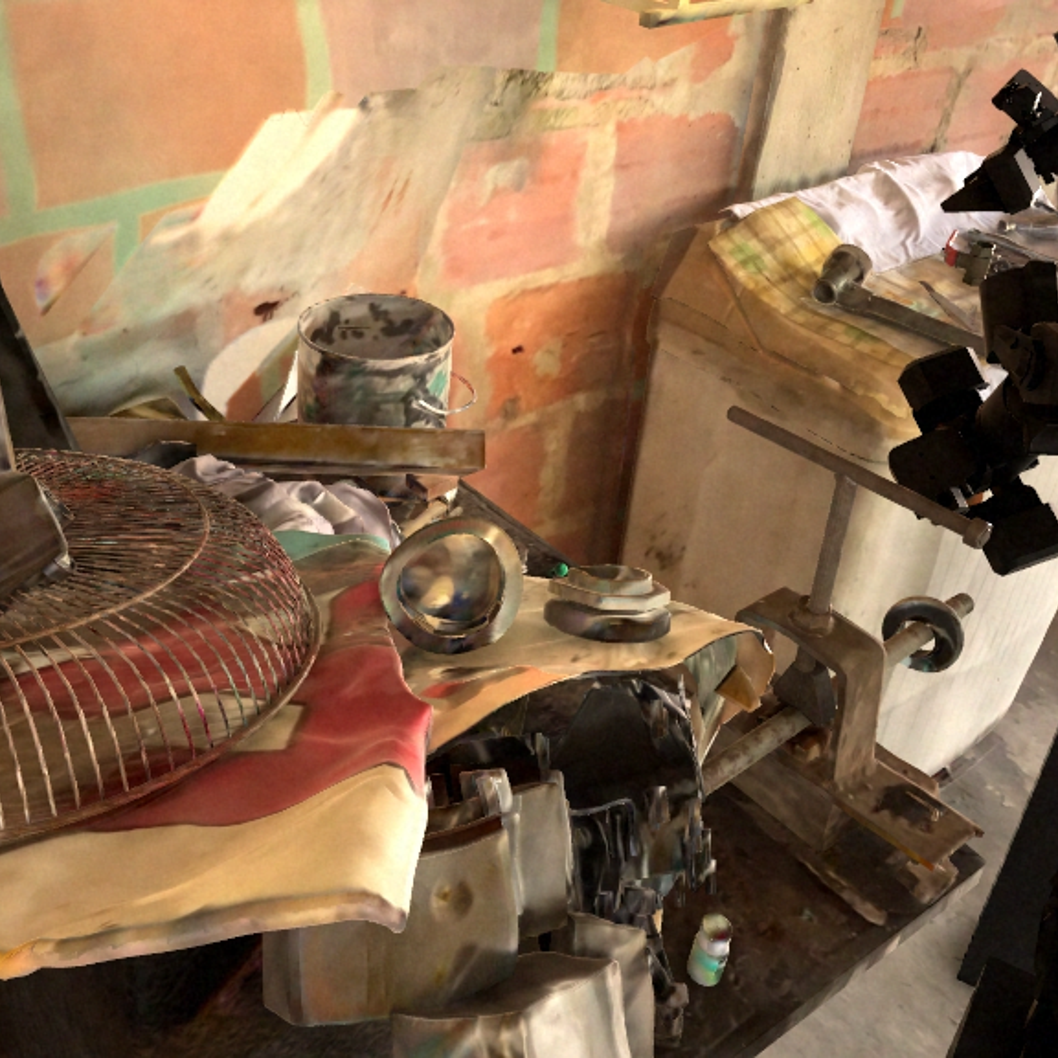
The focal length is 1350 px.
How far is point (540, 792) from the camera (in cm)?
66.2
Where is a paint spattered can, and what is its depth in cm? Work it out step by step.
Position in the image: (366, 386)
Opposite edges: (298, 358), (451, 362)
Size in pixels = √((451 - 298)² + (362 - 358)²) = 153 px
Real size ≈ 15.4 cm
Depth = focal length × real size / size in pixels = 1350 × 15.4 / 153 = 135.9 cm
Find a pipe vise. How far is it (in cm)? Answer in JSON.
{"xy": [847, 783], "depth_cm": 100.8}
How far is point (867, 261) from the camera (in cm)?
167.6
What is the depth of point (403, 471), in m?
1.288
